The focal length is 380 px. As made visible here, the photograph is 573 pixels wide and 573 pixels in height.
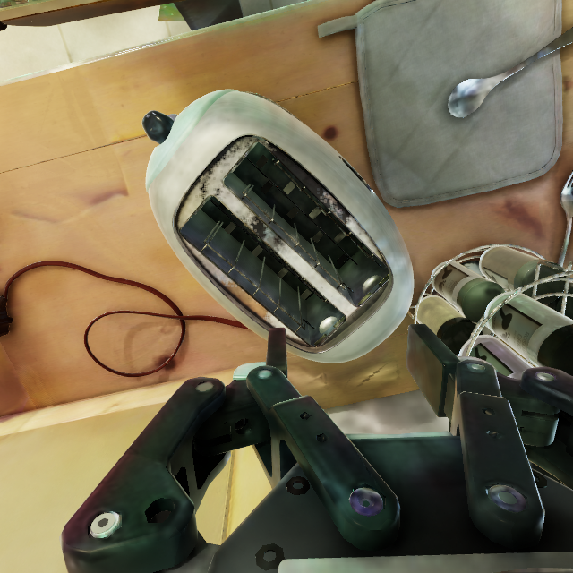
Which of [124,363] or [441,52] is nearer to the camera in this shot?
[441,52]

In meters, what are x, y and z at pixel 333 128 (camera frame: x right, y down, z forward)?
(0.053, -0.177, 0.426)

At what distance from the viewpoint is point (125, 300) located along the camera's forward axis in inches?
19.22

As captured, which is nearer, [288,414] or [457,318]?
[288,414]

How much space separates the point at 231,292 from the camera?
0.298m

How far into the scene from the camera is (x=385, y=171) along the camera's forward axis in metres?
0.434

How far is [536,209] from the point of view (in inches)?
18.12

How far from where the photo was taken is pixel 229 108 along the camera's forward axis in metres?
0.264

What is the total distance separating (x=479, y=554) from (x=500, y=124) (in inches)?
18.25

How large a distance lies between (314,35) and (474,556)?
452 mm

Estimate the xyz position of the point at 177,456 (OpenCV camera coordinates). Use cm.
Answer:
(-2.6, 4.1, 9.3)

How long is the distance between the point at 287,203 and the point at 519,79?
0.915ft

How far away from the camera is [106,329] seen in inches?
19.73

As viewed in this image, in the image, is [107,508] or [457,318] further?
[457,318]

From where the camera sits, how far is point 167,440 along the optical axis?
0.307 feet

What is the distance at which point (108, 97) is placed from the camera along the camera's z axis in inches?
16.19

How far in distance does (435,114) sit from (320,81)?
0.423ft
